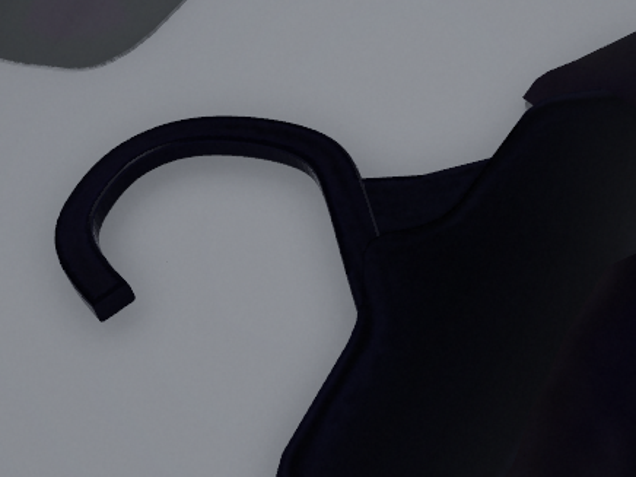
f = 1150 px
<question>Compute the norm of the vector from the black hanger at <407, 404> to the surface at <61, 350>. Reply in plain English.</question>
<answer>Straight-line distance, the black hanger at <407, 404> to the surface at <61, 350>: 8cm.</answer>
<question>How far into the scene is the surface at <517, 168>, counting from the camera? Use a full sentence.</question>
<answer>In camera coordinates, the surface at <517, 168> has a depth of 23cm.</answer>
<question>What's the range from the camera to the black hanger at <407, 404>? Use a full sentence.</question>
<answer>Measured from the camera, the black hanger at <407, 404> is 19cm away.</answer>
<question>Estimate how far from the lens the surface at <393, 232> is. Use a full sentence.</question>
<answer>The surface at <393, 232> has a depth from the camera of 22cm.</answer>
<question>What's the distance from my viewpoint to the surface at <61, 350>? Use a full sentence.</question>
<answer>Along the camera's viewing axis, the surface at <61, 350> is 23cm out.</answer>
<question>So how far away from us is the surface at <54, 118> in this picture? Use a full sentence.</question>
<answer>The distance from the camera to the surface at <54, 118> comes out to 29cm.</answer>
